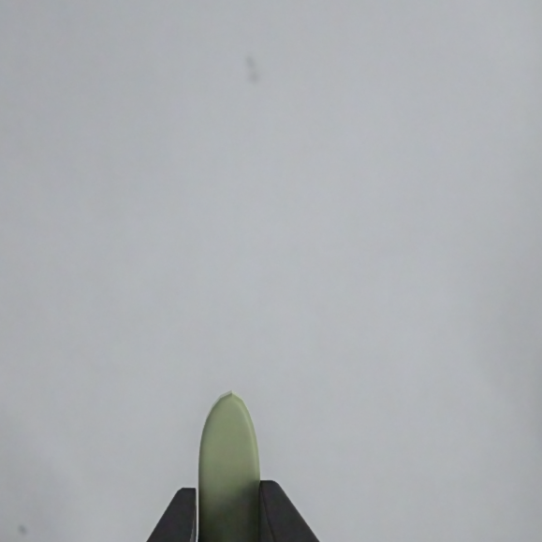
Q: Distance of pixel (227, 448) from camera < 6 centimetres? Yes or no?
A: No.
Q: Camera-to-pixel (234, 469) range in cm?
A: 10.5
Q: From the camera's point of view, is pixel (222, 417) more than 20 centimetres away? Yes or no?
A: No.
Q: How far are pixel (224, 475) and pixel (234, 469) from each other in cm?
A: 0.2
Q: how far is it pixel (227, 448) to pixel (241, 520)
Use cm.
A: 1.3
